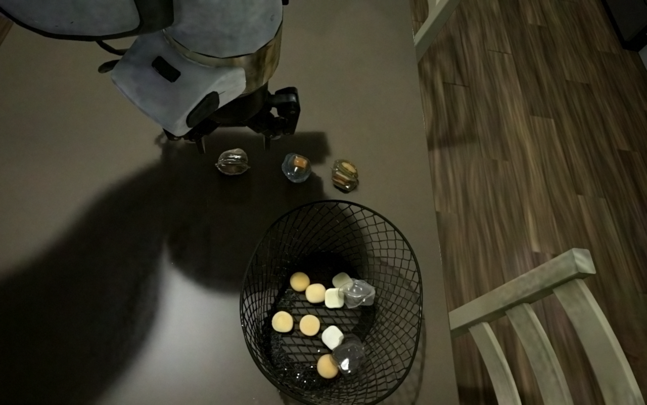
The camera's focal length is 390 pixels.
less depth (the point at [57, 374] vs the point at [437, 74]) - the point at [57, 374]
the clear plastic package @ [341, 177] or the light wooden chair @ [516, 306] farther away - the light wooden chair
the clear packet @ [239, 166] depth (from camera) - 51.2 centimetres
